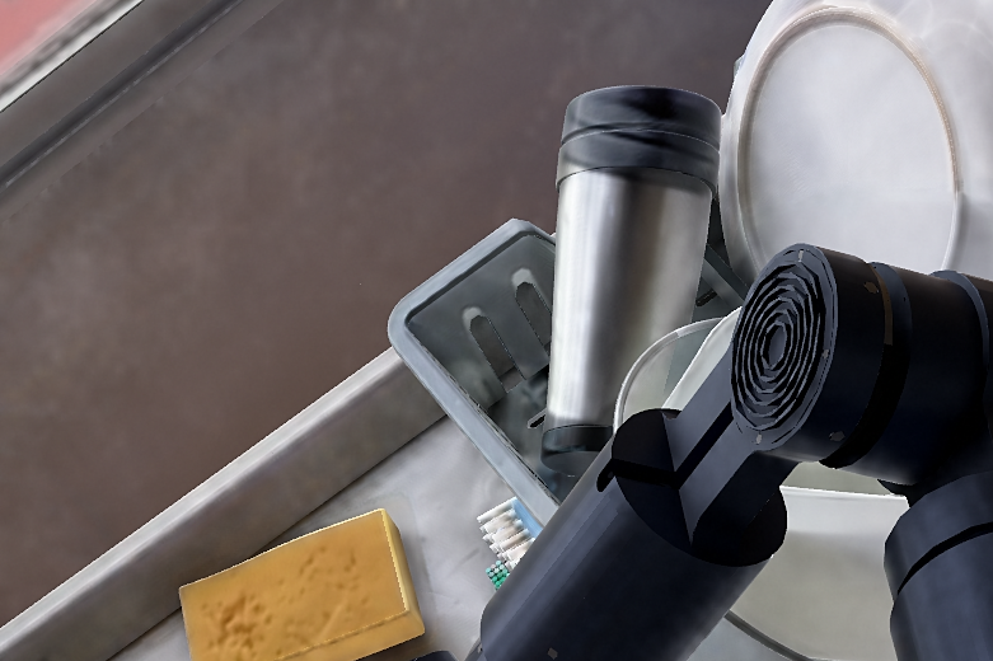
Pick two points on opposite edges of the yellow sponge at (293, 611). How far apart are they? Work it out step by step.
True size ≈ 11.5 cm
Edges: (189, 650), (409, 568)
Size in the image = √((409 − 189)² + (650 − 568)²) = 235 px
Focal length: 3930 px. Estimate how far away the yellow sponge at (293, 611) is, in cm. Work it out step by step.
Depth = focal length × true size ÷ size in the image = 3930 × 11.5 ÷ 235 = 192.3 cm
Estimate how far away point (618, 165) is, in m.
1.888
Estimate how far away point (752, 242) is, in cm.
191.7
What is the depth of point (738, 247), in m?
1.956
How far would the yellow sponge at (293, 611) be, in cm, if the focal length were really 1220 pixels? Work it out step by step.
Depth = focal length × true size ÷ size in the image = 1220 × 11.5 ÷ 235 = 59.7 cm
